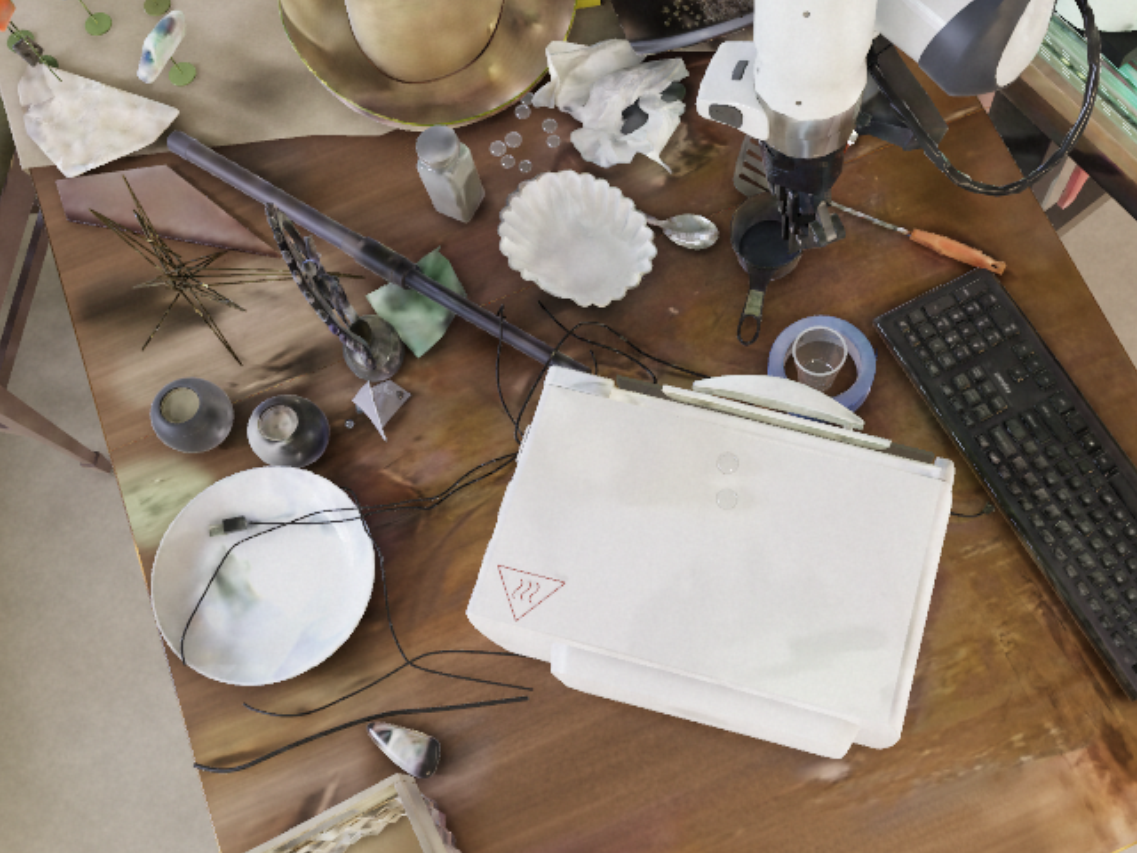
**How distant is the black keyboard at pixel column 1013, row 370 from the white plate at pixel column 246, row 624 in metres? No need to be exact.**
Approximately 0.80 m.

**Edge to edge, how wide is the white toaster oven at pixel column 597, row 569 in metres? No need to be exact.**
0.35 m, roughly.

**Say the depth of the white crumpled sheet at pixel column 610, row 61. Give it in metres. No need to be exact.**
Its depth is about 1.23 m.

